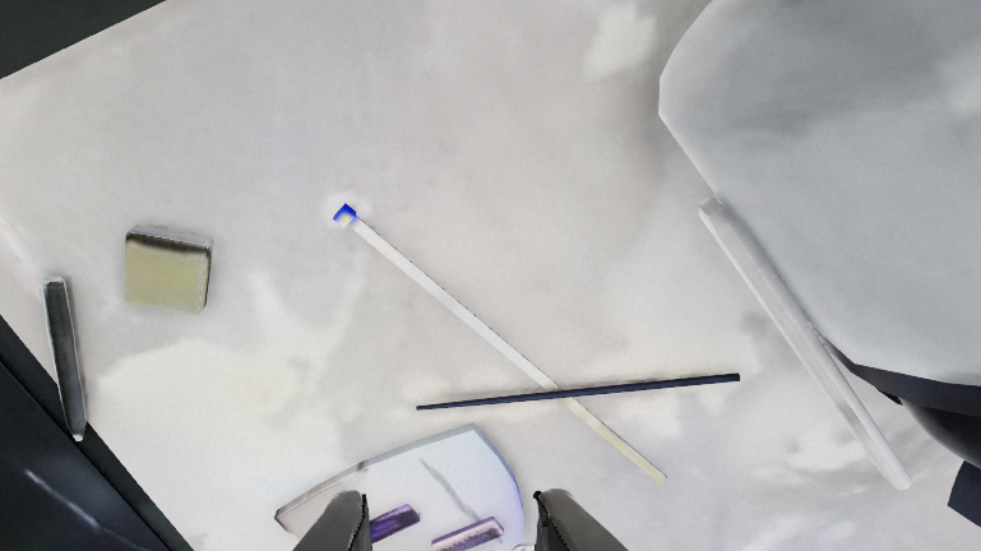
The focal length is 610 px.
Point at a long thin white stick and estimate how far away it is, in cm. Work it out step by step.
Position in the image: (541, 378)
Edges: (338, 210), (554, 390)
Apparent span = √((554 − 338)² + (390 − 210)²) = 281 px
Real span ≈ 12.8 cm
Depth = focal length × real span / apparent span = 610 × 12.8 / 281 = 27.8 cm
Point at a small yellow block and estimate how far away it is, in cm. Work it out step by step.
Position in the image: (172, 269)
Edges: (125, 263), (208, 277)
Apparent span = √((208 − 125)² + (277 − 263)²) = 84 px
Real span ≈ 3.4 cm
Depth = focal length × real span / apparent span = 610 × 3.4 / 84 = 24.7 cm
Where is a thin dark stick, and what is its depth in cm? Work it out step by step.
Position in the image: (490, 401)
Edges: (416, 409), (739, 376)
Apparent span = √((739 − 416)² + (409 − 376)²) = 325 px
Real span ≈ 14.8 cm
Depth = focal length × real span / apparent span = 610 × 14.8 / 325 = 27.8 cm
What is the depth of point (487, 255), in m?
0.254
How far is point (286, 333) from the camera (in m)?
0.276
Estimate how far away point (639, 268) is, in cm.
25.4
